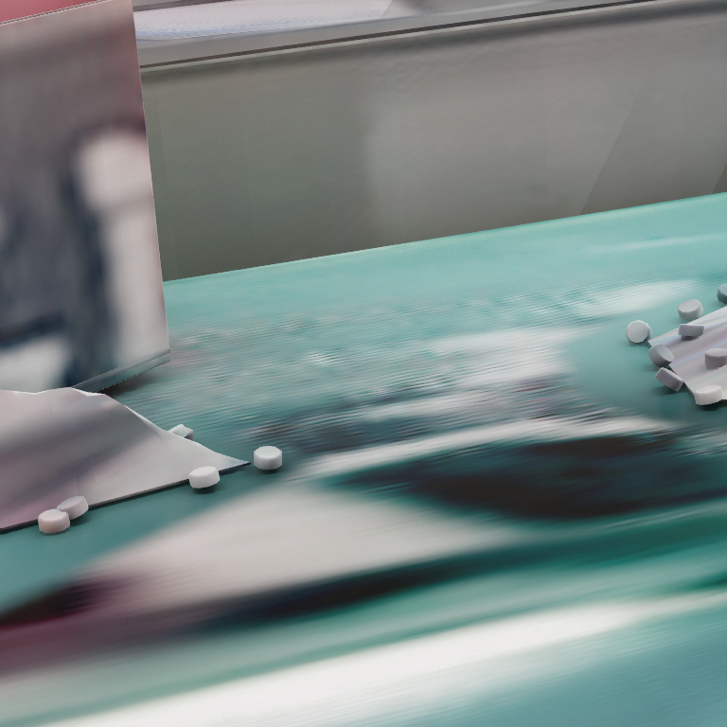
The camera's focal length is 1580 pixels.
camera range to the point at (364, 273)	45.4 cm
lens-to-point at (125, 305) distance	36.7 cm
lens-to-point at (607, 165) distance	104.8 cm
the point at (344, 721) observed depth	23.3 cm
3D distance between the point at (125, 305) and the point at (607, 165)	72.4 cm
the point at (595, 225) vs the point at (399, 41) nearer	The point at (595, 225)
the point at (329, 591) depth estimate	27.2 cm
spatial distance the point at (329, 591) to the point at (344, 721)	4.1 cm
